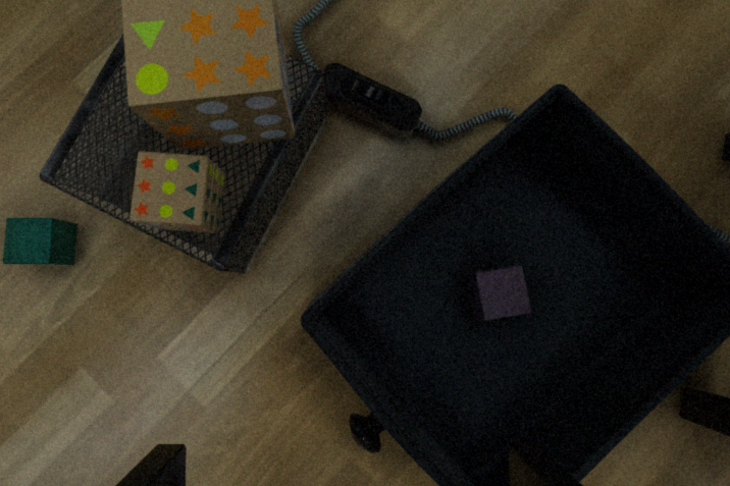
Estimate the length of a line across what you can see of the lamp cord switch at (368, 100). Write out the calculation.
True size ≈ 2.3 cm
Edge pixels: (360, 118), (377, 82)
Size in pixels = sqrt((377 - 360)^2 + (118 - 82)^2) = 40 px
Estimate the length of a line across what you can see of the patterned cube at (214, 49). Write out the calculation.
True size ≈ 6.0 cm
Edge pixels: (125, 60), (284, 42)
Size in pixels = sqrt((284 - 125)^2 + (60 - 42)^2) = 160 px
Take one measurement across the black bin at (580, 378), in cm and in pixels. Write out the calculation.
True size ≈ 16.8 cm
Edge pixels: (394, 439), (664, 181)
Size in pixels = sqrt((664 - 394)^2 + (439 - 181)^2) = 373 px
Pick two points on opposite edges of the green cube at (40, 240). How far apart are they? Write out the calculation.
True size ≈ 2.6 cm
Edge pixels: (40, 218), (40, 265)
Size in pixels = 265 - 218 = 47 px
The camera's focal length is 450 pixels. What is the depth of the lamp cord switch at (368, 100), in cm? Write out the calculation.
Distance = focal length * true size / size in pixels = 450 * 2.3 / 40 = 25.9 cm
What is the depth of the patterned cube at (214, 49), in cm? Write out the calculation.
Distance = focal length * true size / size in pixels = 450 * 6.0 / 160 = 16.9 cm
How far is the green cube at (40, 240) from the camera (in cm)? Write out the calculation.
Distance = focal length * true size / size in pixels = 450 * 2.6 / 47 = 24.9 cm
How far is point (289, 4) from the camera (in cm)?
29.0
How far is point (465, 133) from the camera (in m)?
0.281
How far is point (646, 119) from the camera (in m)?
0.283
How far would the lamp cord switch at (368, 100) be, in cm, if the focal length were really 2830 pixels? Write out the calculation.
Distance = focal length * true size / size in pixels = 2830 * 2.3 / 40 = 162.7 cm
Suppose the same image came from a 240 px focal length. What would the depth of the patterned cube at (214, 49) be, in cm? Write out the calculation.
Distance = focal length * true size / size in pixels = 240 * 6.0 / 160 = 9.0 cm
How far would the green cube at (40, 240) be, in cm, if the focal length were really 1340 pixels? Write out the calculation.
Distance = focal length * true size / size in pixels = 1340 * 2.6 / 47 = 74.1 cm
